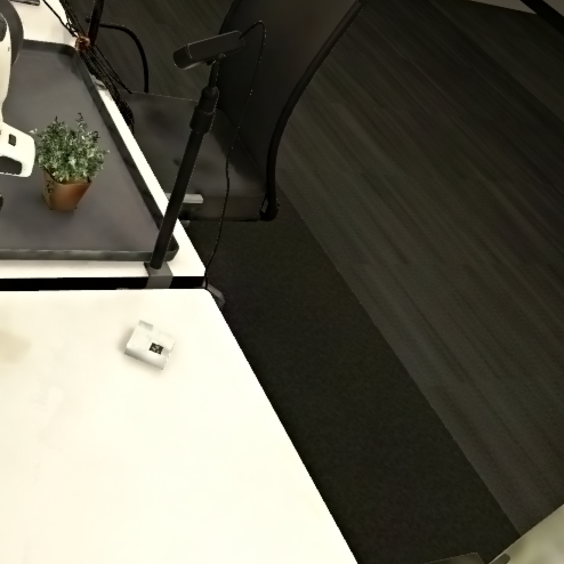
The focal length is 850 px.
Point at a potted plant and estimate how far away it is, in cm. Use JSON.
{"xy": [65, 166], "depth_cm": 154.7}
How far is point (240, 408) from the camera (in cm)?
141.5
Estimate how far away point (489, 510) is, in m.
2.440
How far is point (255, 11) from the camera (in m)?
2.360
